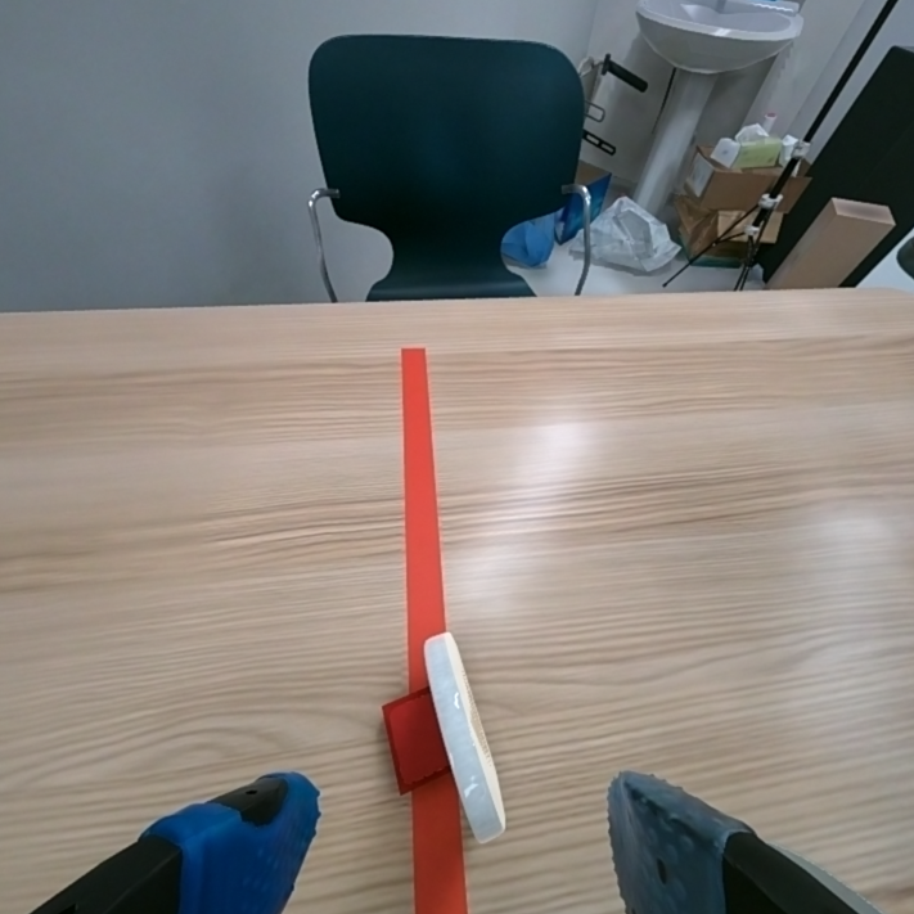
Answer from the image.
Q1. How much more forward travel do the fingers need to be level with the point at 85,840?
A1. ~2.6 inches

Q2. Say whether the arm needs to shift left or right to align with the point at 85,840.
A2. left

